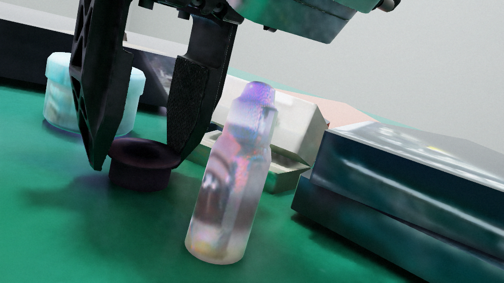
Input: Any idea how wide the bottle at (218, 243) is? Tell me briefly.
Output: Roughly 21 millimeters.
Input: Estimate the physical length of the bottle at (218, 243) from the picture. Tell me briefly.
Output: About 64 millimeters.
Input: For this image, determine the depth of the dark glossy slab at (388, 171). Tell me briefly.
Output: Roughly 153 millimeters.
